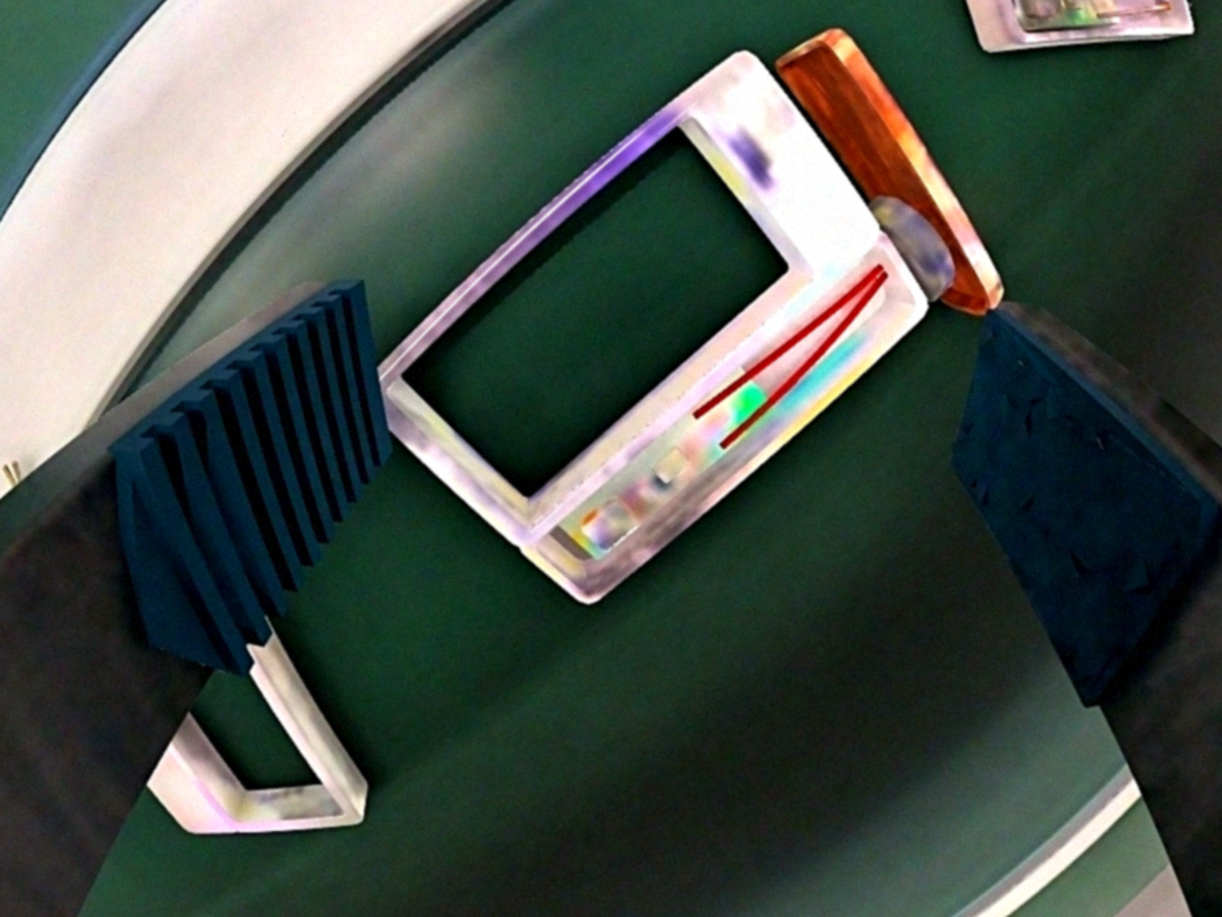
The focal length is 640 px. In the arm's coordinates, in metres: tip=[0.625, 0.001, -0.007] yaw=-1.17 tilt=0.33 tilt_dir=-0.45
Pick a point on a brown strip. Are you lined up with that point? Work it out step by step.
Brown strip: pixel (835, 79)
Spot straight below the gripper: (609, 324)
Gap right in the picture ~ 0.037 m
Gap up in the picture ~ 0.047 m
Picture right, in the arm's axes = (cos(yaw), sin(yaw)) = (cos(-1.17), sin(-1.17)) = (0.390, -0.921)
Picture up, in the arm's axes = (-sin(yaw), cos(yaw)) = (0.921, 0.390)
Move = gap right * picture right + gap up * picture up = 0.037 * (0.390, -0.921) + 0.047 * (0.921, 0.390) = (0.058, -0.016) m
Target = tip + move = (0.625, 0.001) + (0.058, -0.016) = (0.683, -0.015) m
Length of the move = sqrt(0.058**2 + (-0.016)**2) = 0.060 m
Lined up (within 0.02 m)? 0.060 >= 0.02, so no
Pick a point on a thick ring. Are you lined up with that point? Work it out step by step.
Thick ring: pixel (936, 266)
Spot straight below the gripper: (609, 324)
Gap right in the picture ~ 0.054 m
Gap up in the picture ~ 0.014 m
Picture right, in the arm's axes = (cos(yaw), sin(yaw)) = (cos(-1.17), sin(-1.17)) = (0.390, -0.921)
Picture up, in the arm's axes = (-sin(yaw), cos(yaw)) = (0.921, 0.390)
Move = gap right * picture right + gap up * picture up = 0.054 * (0.390, -0.921) + 0.014 * (0.921, 0.390) = (0.034, -0.044) m
Target = tip + move = (0.625, 0.001) + (0.034, -0.044) = (0.659, -0.043) m
Length of the move = sqrt(0.034**2 + (-0.044)**2) = 0.056 m
Lined up (within 0.02 m)? 0.056 >= 0.02, so no
